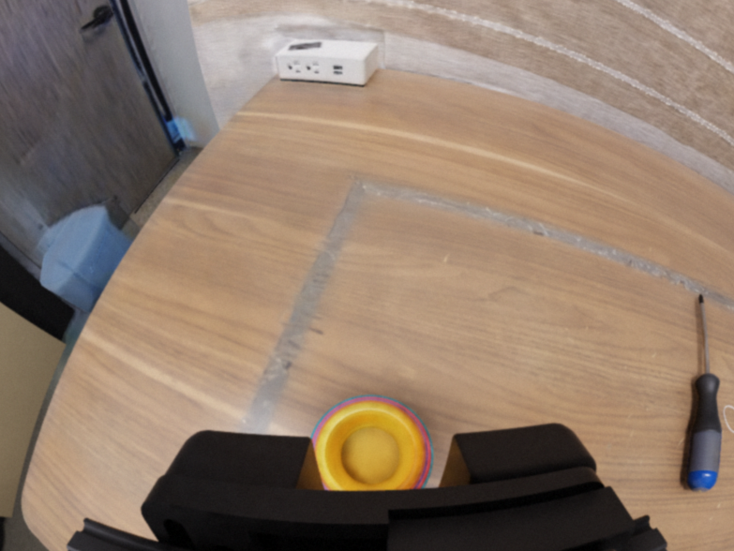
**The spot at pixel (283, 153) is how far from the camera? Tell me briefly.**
15.2in, roughly.

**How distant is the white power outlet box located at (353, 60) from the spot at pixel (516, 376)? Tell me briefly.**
Looks like 17.1in.

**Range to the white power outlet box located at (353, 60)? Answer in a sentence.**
That's 16.8in.

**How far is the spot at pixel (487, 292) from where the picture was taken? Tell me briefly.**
11.3in, roughly.

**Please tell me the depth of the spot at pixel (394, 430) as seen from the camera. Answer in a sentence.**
I'd say 7.7in.

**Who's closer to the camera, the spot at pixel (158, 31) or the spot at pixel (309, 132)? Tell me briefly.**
Going with the spot at pixel (309, 132).

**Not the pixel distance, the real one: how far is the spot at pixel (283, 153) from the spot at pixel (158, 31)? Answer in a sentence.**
The distance is about 61.4in.

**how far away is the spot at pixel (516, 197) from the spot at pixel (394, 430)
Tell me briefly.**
Around 10.7in, point to point.

